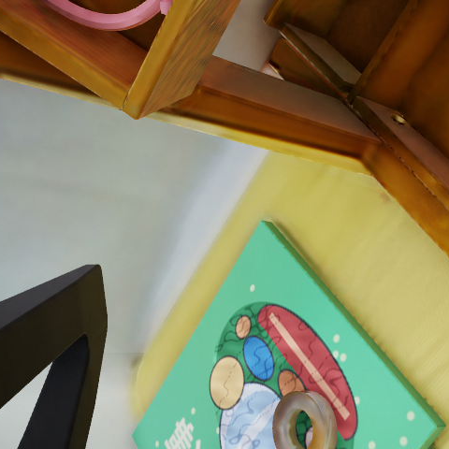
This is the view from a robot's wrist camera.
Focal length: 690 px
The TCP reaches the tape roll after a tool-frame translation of 1.3 inches right, 8.4 inches down and 7.6 inches forward.
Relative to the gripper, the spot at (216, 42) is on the left.
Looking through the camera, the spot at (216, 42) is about 10.5 inches away.
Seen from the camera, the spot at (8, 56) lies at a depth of 9.8 inches.
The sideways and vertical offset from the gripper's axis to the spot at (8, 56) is 3.7 inches left and 0.4 inches up.
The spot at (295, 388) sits 12.5 inches from the gripper's fingertips.
